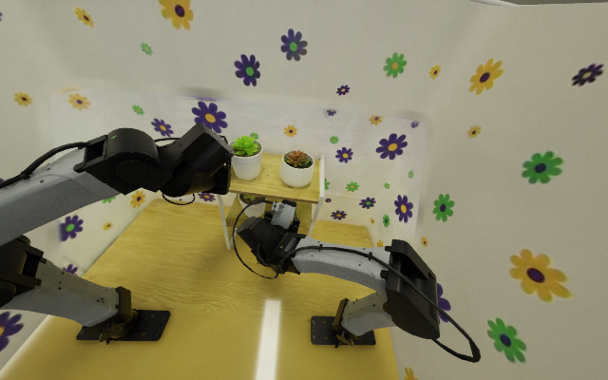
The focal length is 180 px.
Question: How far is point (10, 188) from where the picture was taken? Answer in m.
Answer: The estimated depth of point (10, 188) from the camera is 0.205 metres.

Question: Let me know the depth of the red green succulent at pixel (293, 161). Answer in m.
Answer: The range from the camera to the red green succulent at pixel (293, 161) is 0.504 metres.

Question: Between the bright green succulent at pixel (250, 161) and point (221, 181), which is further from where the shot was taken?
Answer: Of point (221, 181) and the bright green succulent at pixel (250, 161), the camera is farther from the bright green succulent at pixel (250, 161).

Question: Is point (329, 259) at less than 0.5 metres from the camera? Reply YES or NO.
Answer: YES

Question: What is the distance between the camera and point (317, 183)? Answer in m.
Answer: In this image, the depth of point (317, 183) is roughly 0.561 metres.

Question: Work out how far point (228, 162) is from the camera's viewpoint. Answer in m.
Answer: The camera sees point (228, 162) at a depth of 0.314 metres.

